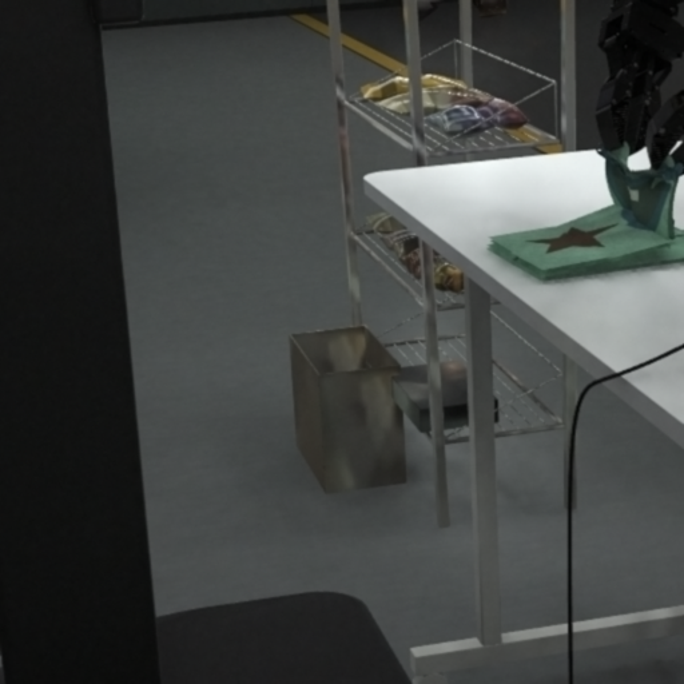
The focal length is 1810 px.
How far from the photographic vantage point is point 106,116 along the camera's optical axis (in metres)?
1.76

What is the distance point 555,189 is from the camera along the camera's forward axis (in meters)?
2.31

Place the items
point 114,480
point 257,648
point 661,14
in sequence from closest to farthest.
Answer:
point 114,480, point 661,14, point 257,648

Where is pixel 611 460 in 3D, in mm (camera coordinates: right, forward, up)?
(515, 3462, -226)

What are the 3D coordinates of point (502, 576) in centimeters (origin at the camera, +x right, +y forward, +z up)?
(26.5, 298.2, -38.7)

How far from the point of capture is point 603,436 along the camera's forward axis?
11.779 feet

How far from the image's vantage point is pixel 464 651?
257.0cm

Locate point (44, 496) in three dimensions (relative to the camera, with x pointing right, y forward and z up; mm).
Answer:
(-302, 1838, -157)

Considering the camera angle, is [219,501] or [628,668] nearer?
[628,668]

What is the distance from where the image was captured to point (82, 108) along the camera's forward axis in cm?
174.3

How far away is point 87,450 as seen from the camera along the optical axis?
1.83 m

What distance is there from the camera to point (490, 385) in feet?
8.11

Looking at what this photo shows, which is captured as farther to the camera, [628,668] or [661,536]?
[661,536]

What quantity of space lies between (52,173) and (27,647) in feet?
1.64

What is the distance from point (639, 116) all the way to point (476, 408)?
59.6 cm

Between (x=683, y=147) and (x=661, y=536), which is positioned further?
(x=661, y=536)

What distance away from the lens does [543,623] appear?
2.81m

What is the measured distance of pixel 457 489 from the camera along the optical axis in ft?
11.03

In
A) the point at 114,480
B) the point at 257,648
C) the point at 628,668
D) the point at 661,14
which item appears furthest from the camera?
the point at 628,668

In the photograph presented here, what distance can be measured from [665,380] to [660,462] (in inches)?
75.77

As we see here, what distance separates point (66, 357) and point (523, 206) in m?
0.68

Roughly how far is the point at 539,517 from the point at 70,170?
165.0 cm

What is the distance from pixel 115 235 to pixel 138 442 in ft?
0.72
